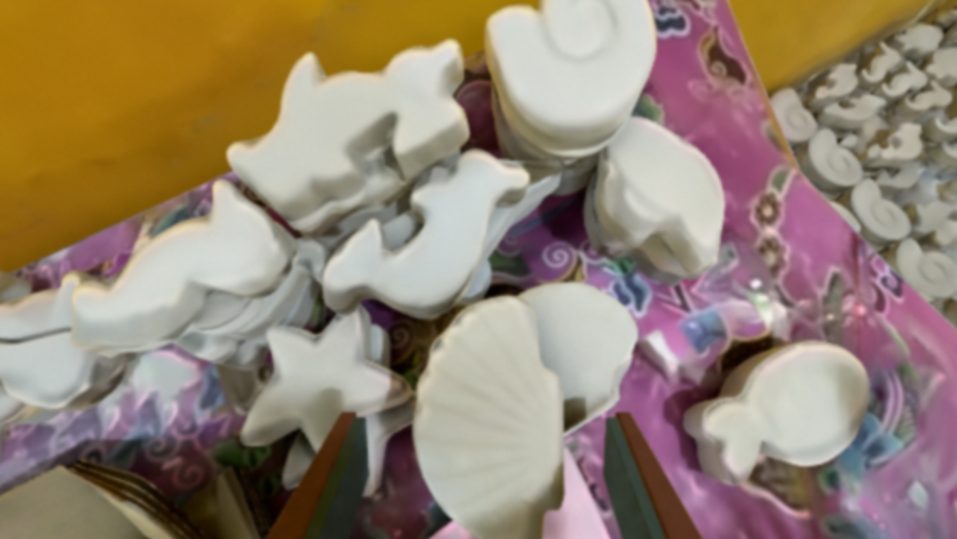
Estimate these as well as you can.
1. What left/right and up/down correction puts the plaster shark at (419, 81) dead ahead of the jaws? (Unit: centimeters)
Left 2.6 cm, up 10.4 cm.
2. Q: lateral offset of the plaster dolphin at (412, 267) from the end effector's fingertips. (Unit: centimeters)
Left 2.7 cm.
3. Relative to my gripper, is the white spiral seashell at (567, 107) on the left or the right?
Right.
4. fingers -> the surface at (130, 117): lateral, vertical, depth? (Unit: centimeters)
Left 19.3 cm, up 8.8 cm, forward 14.2 cm.
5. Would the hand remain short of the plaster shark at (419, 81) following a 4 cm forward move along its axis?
Yes.
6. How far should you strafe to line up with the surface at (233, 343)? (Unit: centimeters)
Left 10.6 cm.
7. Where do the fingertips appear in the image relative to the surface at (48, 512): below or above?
Above.
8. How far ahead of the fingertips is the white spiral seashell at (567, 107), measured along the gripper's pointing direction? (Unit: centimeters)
5.8 cm.
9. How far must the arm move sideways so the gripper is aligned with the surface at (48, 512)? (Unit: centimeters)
Left 16.0 cm.
